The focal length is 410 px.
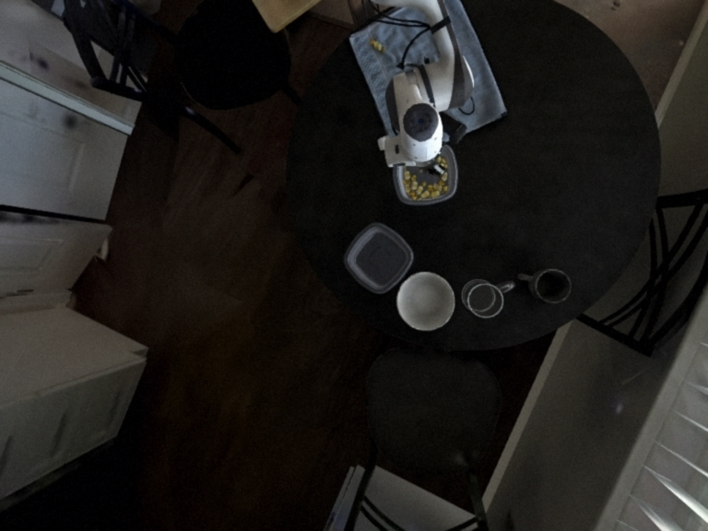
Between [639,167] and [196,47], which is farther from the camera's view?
[196,47]

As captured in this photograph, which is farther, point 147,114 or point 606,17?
point 147,114

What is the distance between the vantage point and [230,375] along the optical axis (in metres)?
2.12

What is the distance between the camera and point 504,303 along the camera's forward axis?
116.9 centimetres

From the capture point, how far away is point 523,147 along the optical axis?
3.806 ft

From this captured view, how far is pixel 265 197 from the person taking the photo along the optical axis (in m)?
2.09

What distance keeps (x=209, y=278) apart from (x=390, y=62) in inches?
56.54

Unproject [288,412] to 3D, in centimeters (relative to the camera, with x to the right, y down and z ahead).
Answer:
(-33.4, 74.4, 205.9)

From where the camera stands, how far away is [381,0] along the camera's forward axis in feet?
2.54

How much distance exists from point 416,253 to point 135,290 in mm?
1715

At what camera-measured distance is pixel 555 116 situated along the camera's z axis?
3.758 feet

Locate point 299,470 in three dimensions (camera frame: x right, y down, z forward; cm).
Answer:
(-27.6, 103.2, 204.8)

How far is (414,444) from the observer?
1.49 metres

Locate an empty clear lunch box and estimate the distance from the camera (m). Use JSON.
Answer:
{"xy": [373, 263], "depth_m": 1.231}

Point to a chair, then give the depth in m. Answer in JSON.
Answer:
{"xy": [414, 393], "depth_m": 1.488}

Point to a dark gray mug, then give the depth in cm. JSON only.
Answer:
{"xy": [544, 289], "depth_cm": 114.3}

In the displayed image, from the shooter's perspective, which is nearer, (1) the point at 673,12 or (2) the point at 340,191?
(2) the point at 340,191

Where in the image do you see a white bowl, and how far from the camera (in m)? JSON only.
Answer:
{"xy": [433, 297], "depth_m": 1.195}

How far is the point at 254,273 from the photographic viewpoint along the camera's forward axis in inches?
82.44

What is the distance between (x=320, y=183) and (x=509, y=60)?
0.65 metres

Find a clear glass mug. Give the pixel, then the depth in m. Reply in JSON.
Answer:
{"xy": [476, 297], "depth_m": 1.164}

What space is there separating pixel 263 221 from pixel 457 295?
122.1 cm
